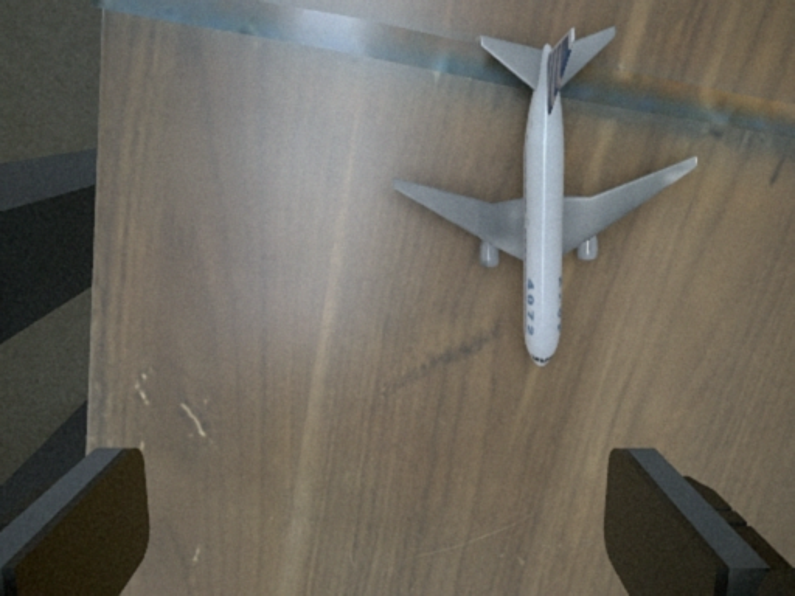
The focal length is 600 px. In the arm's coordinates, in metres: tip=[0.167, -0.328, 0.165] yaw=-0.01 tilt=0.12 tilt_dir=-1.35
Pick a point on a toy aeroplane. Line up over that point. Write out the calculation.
Toy aeroplane: pixel (500, 225)
Where the gripper would land: (378, 260)
Offset right in the image ≈ 0.054 m
Offset up in the image ≈ 0.020 m
Image right, in the arm's axes = (cos(yaw), sin(yaw)) = (cos(-0.01), sin(-0.01)) = (1.000, -0.010)
Image up, in the arm's axes = (-sin(yaw), cos(yaw)) = (0.010, 1.000)
Move = offset right × image right + offset up × image up = 0.054 × (1.000, -0.010) + 0.020 × (0.010, 1.000) = (0.054, 0.019) m
Goal = tip + move = (0.167, -0.328) + (0.054, 0.019) = (0.221, -0.309) m
Length of the move = √(0.054² + 0.019²) = 0.057 m
Lined up before the move (within 0.02 m)? 0.057 ≥ 0.02, so no
